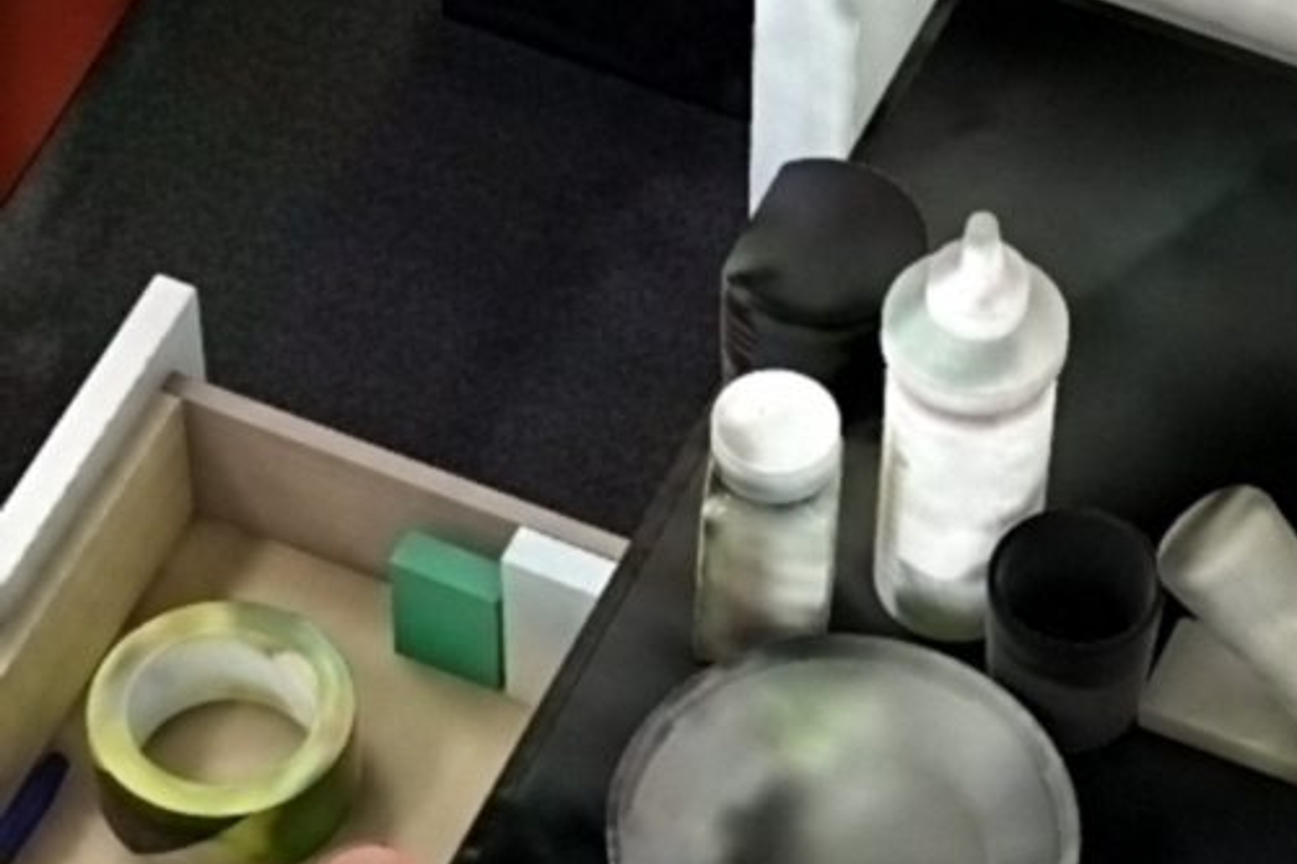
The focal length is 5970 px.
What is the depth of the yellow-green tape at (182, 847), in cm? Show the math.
Actual span ≈ 10.9 cm
Edges: (91, 757), (357, 727)
Span in pixels = √((357 − 91)² + (757 − 727)²) = 268 px
Distance = focal length × actual span / span in pixels = 5970 × 10.9 / 268 = 242.8 cm
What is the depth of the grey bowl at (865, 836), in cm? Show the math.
Actual span ≈ 14.1 cm
Edges: (606, 835), (1078, 835)
Span in pixels = 1078 − 606 = 472 px
Distance = focal length × actual span / span in pixels = 5970 × 14.1 / 472 = 178.3 cm
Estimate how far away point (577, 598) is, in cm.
244.3
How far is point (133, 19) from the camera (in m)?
3.688
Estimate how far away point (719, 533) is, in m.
1.798
